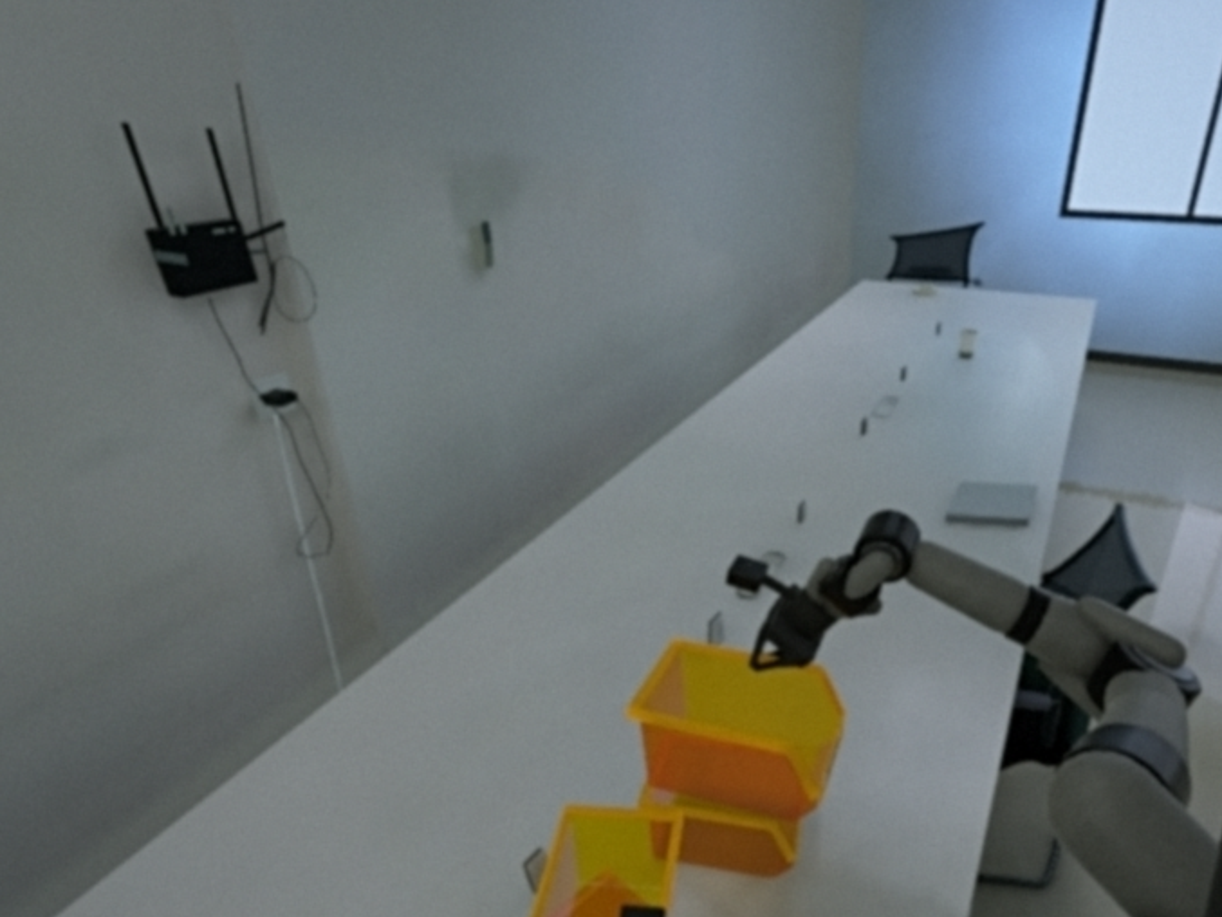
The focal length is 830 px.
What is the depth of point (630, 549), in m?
2.079
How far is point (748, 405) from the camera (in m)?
2.942
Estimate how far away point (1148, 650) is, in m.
0.807
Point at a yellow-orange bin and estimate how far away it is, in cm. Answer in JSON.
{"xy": [722, 710], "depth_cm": 110.7}
